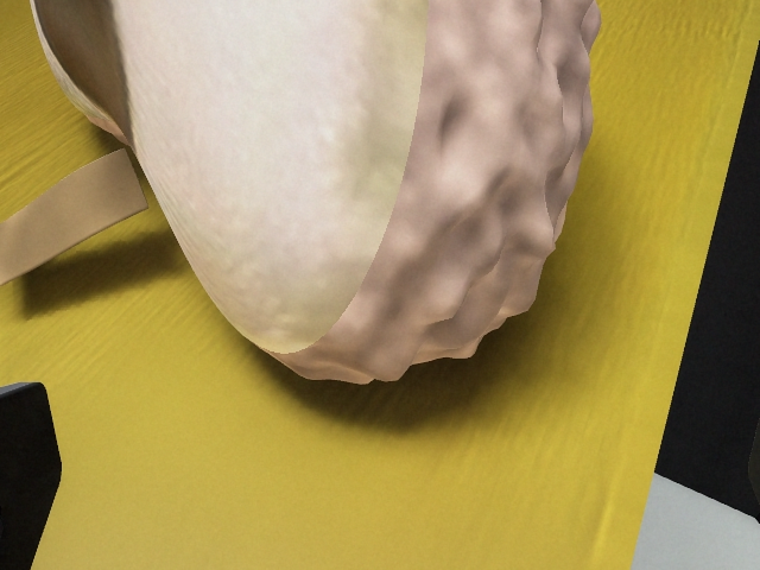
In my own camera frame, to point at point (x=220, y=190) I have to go up.
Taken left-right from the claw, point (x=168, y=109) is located 4.7 centimeters left.
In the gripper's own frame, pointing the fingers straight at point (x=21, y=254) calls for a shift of 9.8 centimeters left and 1.7 centimeters down.
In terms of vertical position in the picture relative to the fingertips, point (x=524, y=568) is further down.
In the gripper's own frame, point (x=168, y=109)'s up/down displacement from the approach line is 2.6 centimeters up.
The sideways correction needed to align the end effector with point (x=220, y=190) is 3.5 centimeters left.
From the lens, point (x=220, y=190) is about 14.7 centimeters away.
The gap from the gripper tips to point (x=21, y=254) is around 14.5 centimeters.
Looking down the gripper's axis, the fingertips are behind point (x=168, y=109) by 7.5 centimeters.
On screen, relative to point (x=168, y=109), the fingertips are lower.
